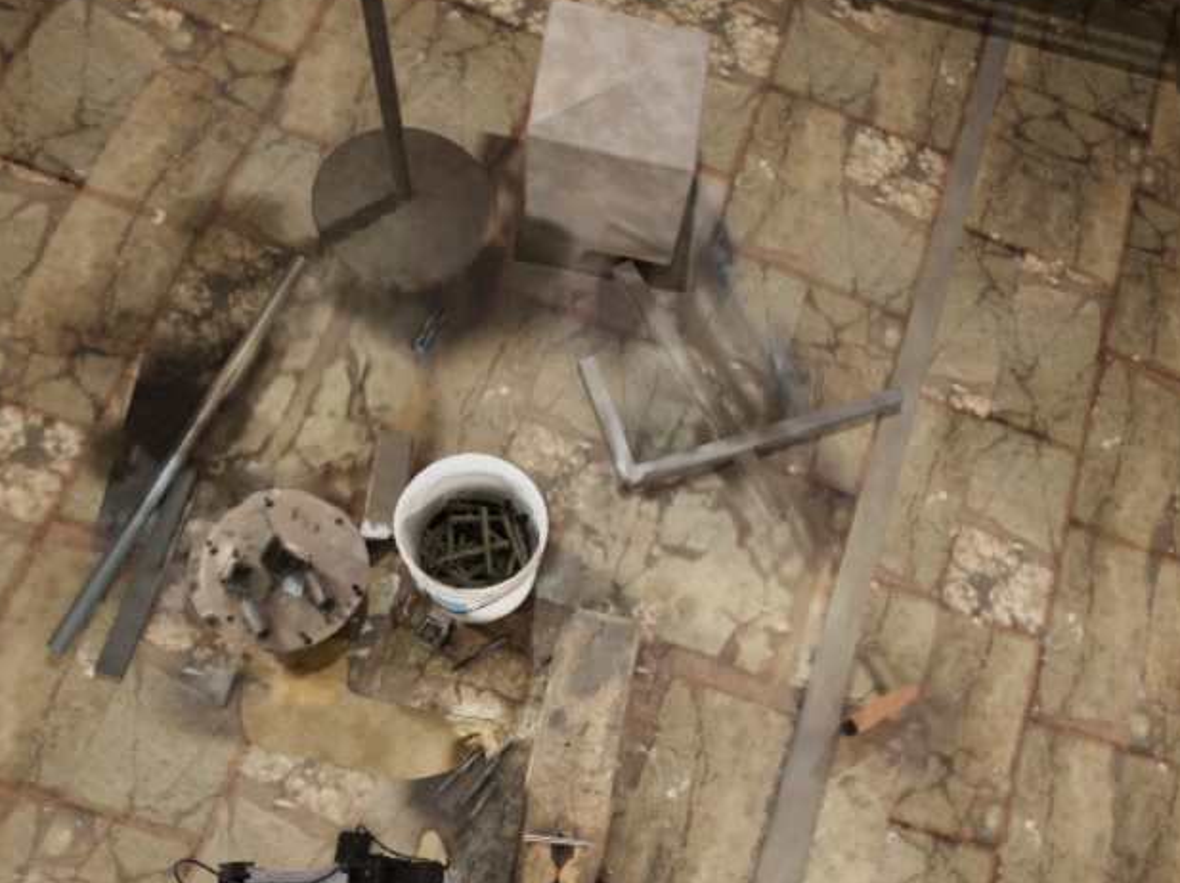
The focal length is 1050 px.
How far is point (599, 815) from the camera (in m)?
2.35
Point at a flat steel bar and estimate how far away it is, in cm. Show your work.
Location: (188, 473)
Edges: (107, 676), (218, 410)
Size in pixels = √((218 - 107)² + (676 - 410)²) = 288 px
True size ≈ 66.5 cm
Distance from the camera = focal length · true size / size in pixels = 1050 · 66.5 / 288 = 242.4 cm
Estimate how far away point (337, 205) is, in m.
2.71
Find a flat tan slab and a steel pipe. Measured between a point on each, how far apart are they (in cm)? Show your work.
Flat tan slab: pixel (423, 742), depth ≈ 244.6 cm
Steel pipe: pixel (123, 547), depth ≈ 237.1 cm
Offset across the image ≈ 79.5 cm
Depth offset = 244.6 - 237.1 = 7.5 cm
Straight-line distance = √(offset across the image² + depth offset²) = √(79.5² + 7.5²) = 79.9 cm
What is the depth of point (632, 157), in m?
2.47
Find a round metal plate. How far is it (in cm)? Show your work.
Location: (301, 557)
Edges: (278, 489), (278, 651)
Size in pixels = 651 - 489 = 162 px
True size ≈ 37.9 cm
Distance from the camera = focal length · true size / size in pixels = 1050 · 37.9 / 162 = 245.6 cm
